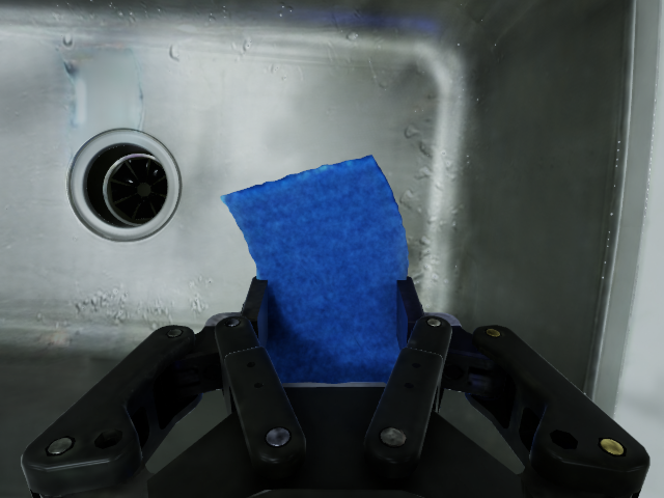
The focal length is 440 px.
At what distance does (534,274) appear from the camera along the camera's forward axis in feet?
1.071

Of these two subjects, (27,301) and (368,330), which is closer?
(368,330)

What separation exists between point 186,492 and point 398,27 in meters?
0.452

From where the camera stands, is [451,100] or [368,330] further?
[451,100]

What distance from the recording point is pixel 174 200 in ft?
1.550

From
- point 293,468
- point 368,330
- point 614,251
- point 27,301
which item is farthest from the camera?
point 27,301

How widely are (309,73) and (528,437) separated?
0.413 metres

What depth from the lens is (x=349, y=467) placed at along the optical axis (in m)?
0.096

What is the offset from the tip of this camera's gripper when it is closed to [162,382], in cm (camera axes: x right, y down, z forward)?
(-5.5, 2.4, -5.4)

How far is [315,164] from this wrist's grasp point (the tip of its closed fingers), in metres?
0.289

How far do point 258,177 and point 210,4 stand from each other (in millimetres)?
172

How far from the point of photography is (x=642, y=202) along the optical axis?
231 millimetres

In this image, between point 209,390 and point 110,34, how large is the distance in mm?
442

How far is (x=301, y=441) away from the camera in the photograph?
96 millimetres

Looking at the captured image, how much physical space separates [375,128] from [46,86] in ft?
1.120

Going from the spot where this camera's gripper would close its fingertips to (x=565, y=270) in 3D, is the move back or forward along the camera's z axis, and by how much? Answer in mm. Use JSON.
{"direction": "forward", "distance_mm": 94}

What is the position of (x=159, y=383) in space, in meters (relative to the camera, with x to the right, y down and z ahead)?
(-0.057, 0.044, 0.147)

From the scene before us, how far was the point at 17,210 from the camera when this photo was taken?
1.526 ft

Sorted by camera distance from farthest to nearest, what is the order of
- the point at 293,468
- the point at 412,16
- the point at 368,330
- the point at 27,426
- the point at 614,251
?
the point at 412,16 > the point at 27,426 > the point at 614,251 > the point at 368,330 > the point at 293,468

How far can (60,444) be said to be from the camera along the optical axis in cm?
9.8

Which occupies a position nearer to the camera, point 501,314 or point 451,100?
point 501,314

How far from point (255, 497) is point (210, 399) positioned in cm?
36.1

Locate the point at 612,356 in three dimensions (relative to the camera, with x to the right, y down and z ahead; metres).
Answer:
(0.152, 0.058, 0.241)

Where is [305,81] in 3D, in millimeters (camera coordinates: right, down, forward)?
(-27, -173, 457)

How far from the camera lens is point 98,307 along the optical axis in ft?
1.526

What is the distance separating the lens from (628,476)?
0.309ft

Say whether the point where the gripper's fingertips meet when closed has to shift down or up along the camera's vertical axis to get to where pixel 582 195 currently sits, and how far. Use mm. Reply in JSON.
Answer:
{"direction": "up", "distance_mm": 53}
